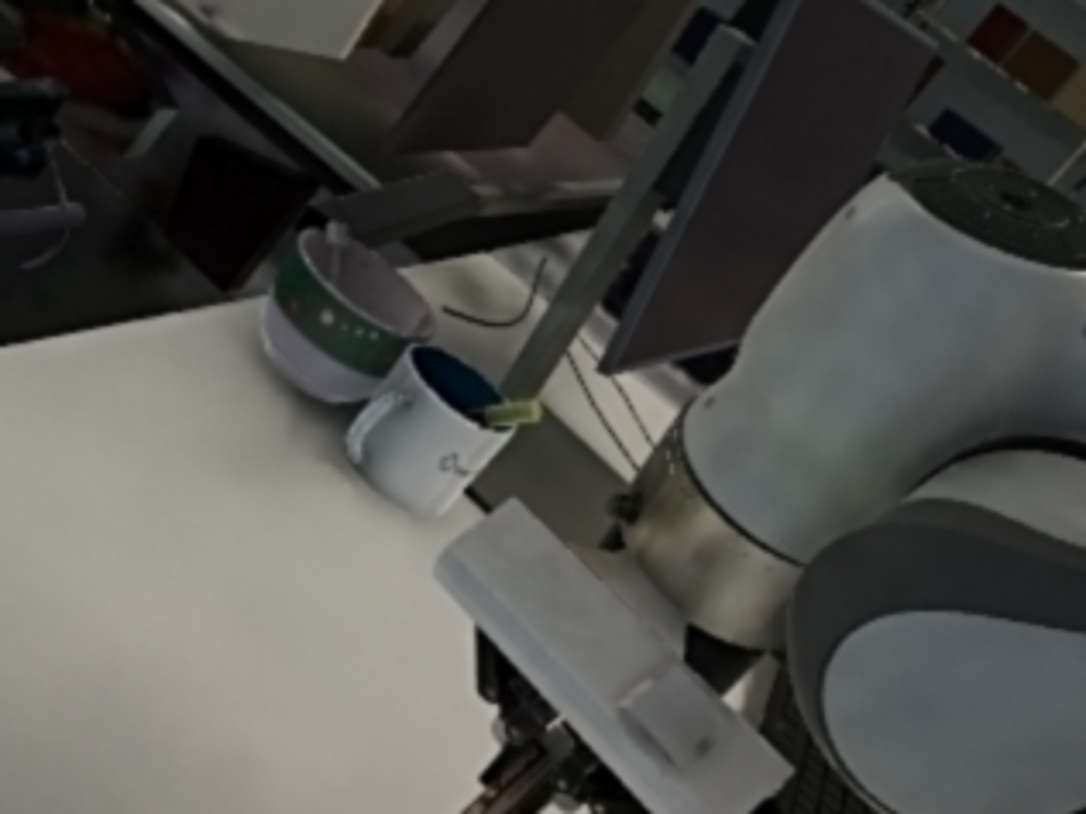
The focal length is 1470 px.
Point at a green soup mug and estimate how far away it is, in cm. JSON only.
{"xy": [331, 324], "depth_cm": 113.1}
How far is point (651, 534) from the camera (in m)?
0.53
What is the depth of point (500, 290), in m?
1.69
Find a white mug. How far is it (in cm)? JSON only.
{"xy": [424, 472], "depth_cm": 110.4}
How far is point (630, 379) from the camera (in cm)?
170.9
